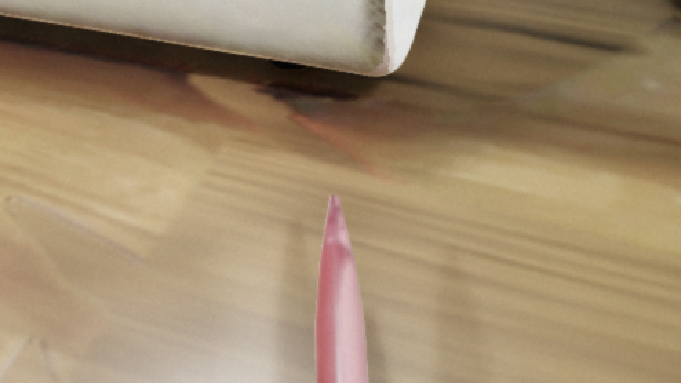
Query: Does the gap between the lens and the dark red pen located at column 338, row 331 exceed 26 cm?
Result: Nope.
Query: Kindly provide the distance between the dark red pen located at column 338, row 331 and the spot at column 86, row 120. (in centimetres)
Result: Around 12.8 cm, point to point.
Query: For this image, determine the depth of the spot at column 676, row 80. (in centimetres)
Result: Roughly 21.7 cm from the viewpoint.
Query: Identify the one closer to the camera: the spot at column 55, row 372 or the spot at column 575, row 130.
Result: The spot at column 55, row 372, it seems.
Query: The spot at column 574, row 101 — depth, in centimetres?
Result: Approximately 21.2 cm.
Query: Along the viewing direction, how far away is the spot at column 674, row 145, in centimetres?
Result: I'd estimate 19.9 cm.
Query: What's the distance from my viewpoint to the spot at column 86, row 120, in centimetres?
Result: It's 21.3 cm away.
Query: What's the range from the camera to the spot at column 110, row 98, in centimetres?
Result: Roughly 21.9 cm.
